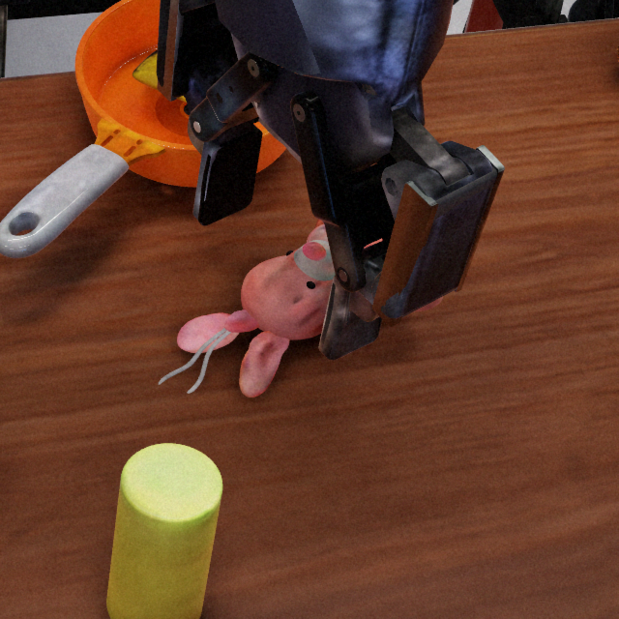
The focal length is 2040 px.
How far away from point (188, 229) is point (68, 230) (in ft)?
0.144

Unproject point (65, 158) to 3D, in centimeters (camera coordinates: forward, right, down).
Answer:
(77.0, -9.2, -5.7)

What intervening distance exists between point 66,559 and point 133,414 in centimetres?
6.5

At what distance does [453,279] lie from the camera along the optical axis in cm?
64.9

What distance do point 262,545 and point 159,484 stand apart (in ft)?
0.251

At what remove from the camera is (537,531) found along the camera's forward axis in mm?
674

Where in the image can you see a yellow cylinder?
(162, 528)

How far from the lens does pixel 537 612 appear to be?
65.0cm

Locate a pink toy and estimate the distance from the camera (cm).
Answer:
[276, 308], 70.0 cm

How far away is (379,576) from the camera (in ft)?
2.138

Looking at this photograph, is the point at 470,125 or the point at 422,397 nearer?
the point at 422,397

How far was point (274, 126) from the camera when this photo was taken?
663 mm

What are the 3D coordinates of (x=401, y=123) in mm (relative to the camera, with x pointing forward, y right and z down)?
(623, 28, -57)

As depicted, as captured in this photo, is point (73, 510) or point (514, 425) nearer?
point (73, 510)

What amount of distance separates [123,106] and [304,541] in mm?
213

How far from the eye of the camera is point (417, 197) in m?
0.606

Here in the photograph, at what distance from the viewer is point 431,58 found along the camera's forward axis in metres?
0.619

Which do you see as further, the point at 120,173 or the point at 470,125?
the point at 470,125

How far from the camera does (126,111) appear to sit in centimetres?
78.7
